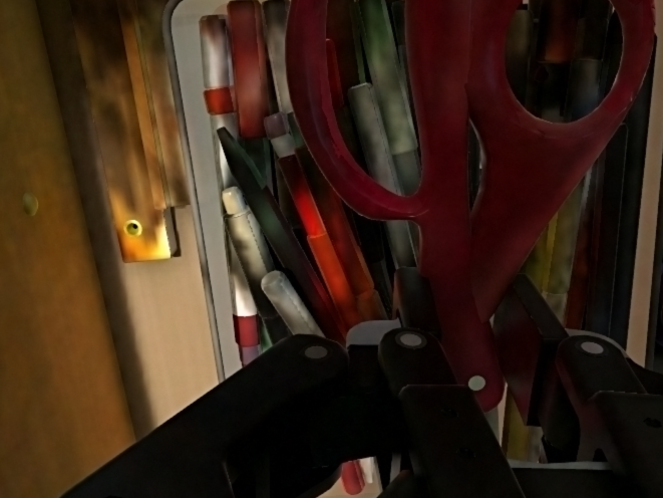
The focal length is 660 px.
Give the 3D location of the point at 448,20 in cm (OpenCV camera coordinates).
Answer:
(2.4, -4.7, 13.7)

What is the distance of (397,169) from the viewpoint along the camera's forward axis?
22.4 cm

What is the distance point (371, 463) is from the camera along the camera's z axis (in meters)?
0.276

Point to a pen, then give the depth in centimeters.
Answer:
[601, 224], 21.6 centimeters

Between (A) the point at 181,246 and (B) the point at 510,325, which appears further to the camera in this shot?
(A) the point at 181,246

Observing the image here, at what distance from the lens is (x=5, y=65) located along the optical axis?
22.0cm

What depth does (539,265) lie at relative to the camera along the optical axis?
230 mm

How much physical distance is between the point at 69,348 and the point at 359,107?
139mm

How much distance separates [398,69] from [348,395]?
0.428ft

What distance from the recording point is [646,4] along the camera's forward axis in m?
0.136

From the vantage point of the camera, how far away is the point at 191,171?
20.6 centimetres

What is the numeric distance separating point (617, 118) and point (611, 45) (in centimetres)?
7.3

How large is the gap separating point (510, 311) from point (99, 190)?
178 mm

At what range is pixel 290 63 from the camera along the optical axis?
141 millimetres

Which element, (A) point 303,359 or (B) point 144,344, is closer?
(A) point 303,359

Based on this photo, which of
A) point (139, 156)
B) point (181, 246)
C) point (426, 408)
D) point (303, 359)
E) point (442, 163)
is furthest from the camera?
point (181, 246)

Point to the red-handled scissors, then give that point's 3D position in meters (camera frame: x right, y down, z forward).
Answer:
[461, 87], at (0.028, -0.035, 0.142)

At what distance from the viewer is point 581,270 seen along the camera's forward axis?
0.748 feet

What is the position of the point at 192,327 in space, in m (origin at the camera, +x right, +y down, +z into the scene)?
(-0.060, 0.034, 0.286)
